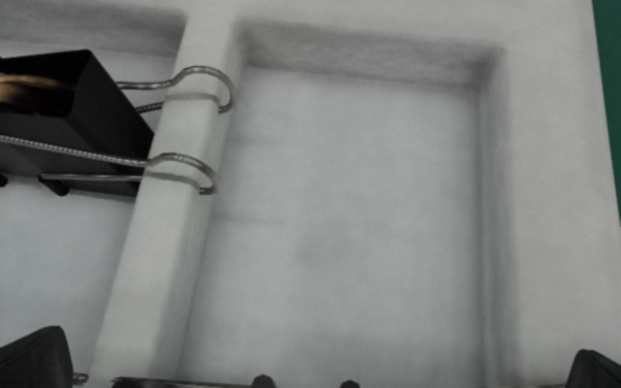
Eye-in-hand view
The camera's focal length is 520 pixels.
In end-effector terms, how much left/right and up/down until the tool tip points at the spot at pixel 16,68? Left by 80 mm, up by 42 mm
How do I get my jaws over to the spot at pixel 213,15? Need all three directions. Left by 34 mm, up by 52 mm, forward by 97 mm
Compute the lateral displacement of the spot at pixel 146,377 from the center of the fingertips. Left by 38 mm
Camera-to-spot at pixel 146,377 range? Approx. 119 mm
How far does the TCP still need to travel forward to reach the level of the spot at pixel 16,68? Approx. 61 mm
